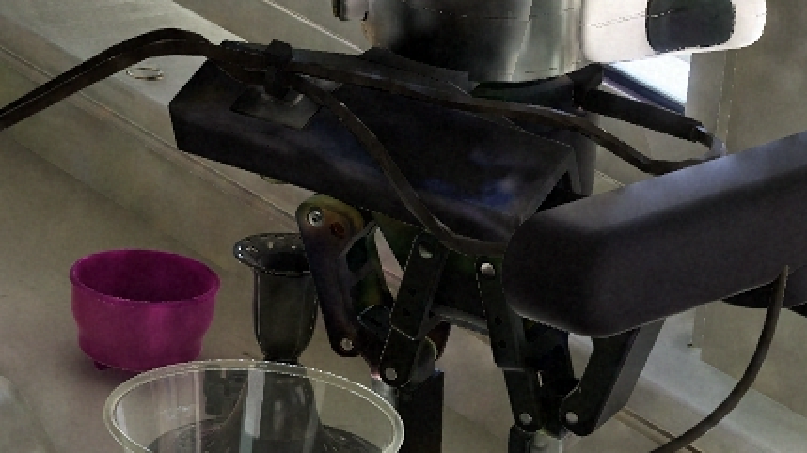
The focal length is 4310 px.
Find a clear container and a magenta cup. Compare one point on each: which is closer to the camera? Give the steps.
Clear container: at (271, 414), depth ≈ 141.1 cm
Magenta cup: at (157, 329), depth ≈ 165.3 cm
Comparison: 141.1 < 165.3
Closer to the camera: clear container
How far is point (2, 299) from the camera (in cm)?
173.1
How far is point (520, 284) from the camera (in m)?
1.145
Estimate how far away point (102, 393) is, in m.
1.651
